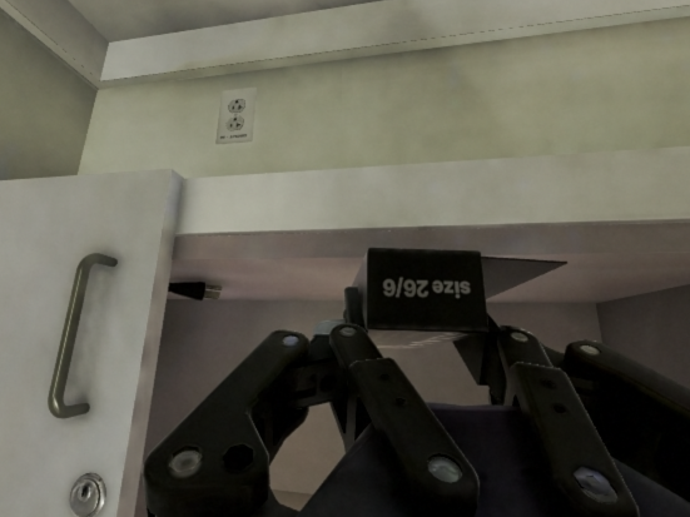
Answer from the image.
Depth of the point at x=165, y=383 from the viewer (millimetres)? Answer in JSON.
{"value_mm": 572}
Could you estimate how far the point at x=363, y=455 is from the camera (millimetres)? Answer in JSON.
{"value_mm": 80}
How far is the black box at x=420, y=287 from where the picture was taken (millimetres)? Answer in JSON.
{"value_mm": 132}
